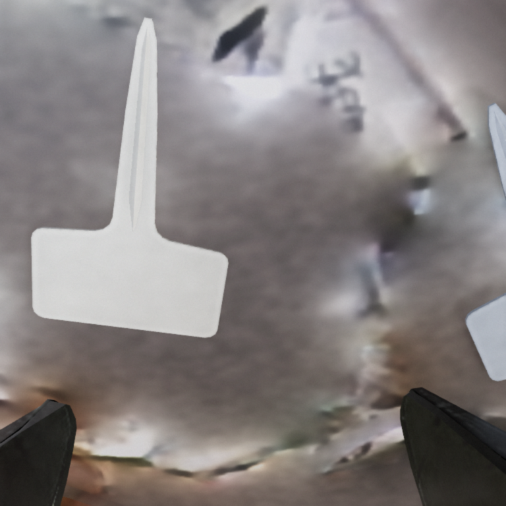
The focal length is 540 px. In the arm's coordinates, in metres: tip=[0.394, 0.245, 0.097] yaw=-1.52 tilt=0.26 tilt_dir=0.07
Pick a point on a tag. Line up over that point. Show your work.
Tag: pixel (116, 261)
Where the gripper would land: (234, 287)
Error right in the picture ~ -0.037 m
Error up in the picture ~ 0.012 m
Picture right, in the arm's axes = (cos(yaw), sin(yaw)) = (cos(-1.52), sin(-1.52)) = (0.051, -0.999)
Picture up, in the arm's axes = (-sin(yaw), cos(yaw)) = (0.999, 0.051)
Move = error right * picture right + error up * picture up = -0.037 * (0.051, -0.999) + 0.012 * (0.999, 0.051) = (0.010, 0.038) m
Target = tip + move = (0.394, 0.245) + (0.010, 0.038) = (0.404, 0.283) m
Distance to move = sqrt(0.010**2 + 0.038**2) = 0.039 m
Lined up before moving (within 0.02 m)? 0.039 >= 0.02, so no
